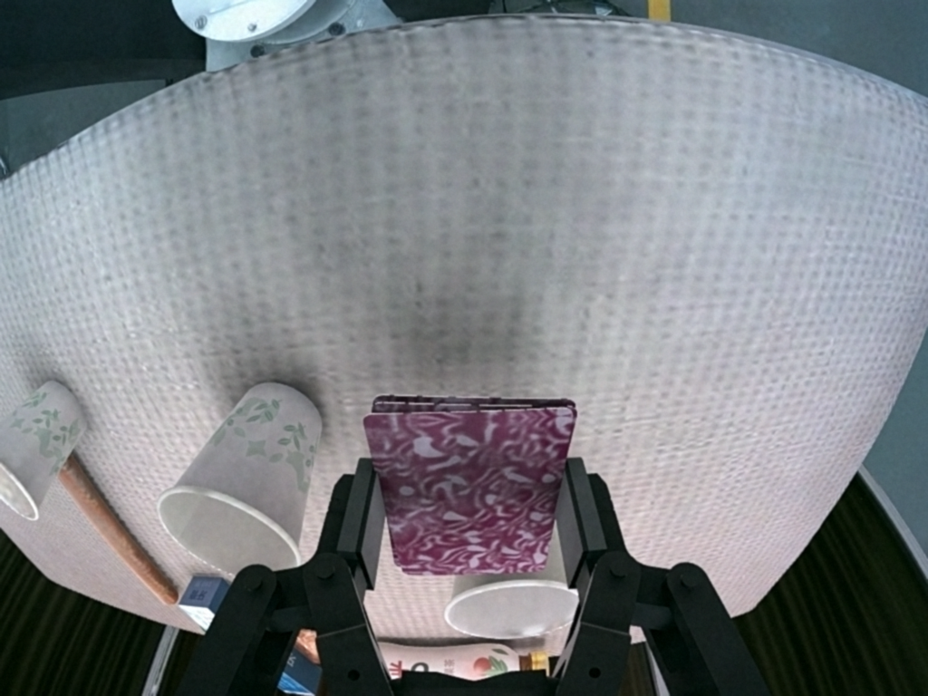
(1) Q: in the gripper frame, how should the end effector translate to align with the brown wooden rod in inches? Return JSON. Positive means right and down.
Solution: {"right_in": -13.5, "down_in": 6.0}
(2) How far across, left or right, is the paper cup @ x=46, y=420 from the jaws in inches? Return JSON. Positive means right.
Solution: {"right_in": -11.5}
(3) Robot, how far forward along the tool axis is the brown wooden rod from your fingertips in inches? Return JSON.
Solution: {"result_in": 2.9}
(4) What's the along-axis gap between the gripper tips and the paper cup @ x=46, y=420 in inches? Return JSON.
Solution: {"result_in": 2.1}
